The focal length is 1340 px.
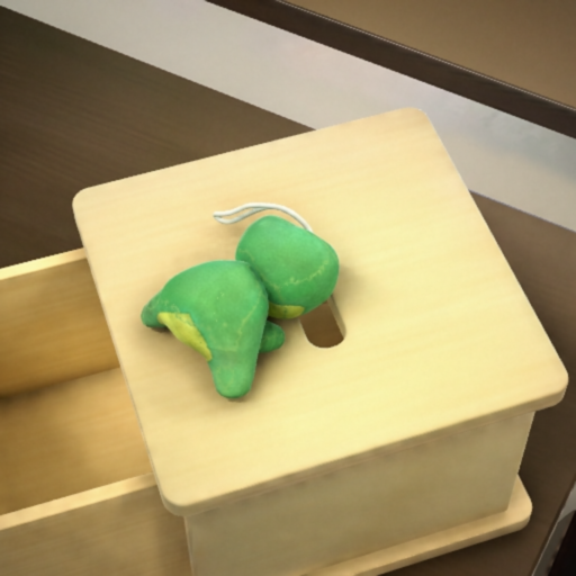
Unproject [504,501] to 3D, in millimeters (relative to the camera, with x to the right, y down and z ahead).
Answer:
(89, 88, 550)

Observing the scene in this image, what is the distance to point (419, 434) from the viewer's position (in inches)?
18.32

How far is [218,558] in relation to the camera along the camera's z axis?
1.656 ft

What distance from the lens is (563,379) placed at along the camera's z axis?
0.478 metres

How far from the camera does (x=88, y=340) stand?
573mm

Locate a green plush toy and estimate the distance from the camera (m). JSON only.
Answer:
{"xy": [222, 330], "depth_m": 0.461}

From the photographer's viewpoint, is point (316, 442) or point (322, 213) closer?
point (316, 442)

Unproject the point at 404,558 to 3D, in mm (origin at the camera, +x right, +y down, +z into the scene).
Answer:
(48, 111, 547)

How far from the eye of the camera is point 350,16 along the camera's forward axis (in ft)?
1.856

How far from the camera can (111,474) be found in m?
0.564

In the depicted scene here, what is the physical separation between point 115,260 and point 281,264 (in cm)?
7.5

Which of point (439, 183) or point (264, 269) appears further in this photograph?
point (439, 183)

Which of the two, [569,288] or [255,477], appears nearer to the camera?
[255,477]

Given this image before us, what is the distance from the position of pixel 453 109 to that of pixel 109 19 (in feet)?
1.554

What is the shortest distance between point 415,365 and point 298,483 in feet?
0.196

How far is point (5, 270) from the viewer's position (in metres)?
0.526

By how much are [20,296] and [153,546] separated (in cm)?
11.4

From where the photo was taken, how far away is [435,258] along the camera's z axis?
20.10 inches
